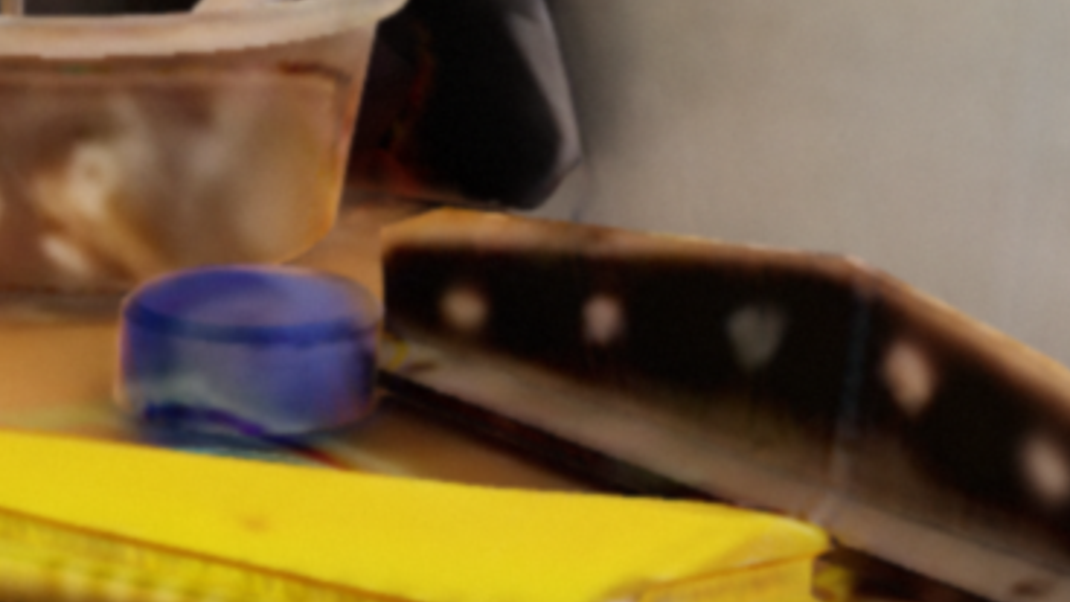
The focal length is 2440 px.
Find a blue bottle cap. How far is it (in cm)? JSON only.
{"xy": [231, 356], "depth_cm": 31.0}
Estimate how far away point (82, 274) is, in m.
0.36
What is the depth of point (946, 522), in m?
0.28
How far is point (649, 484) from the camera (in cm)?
29.7
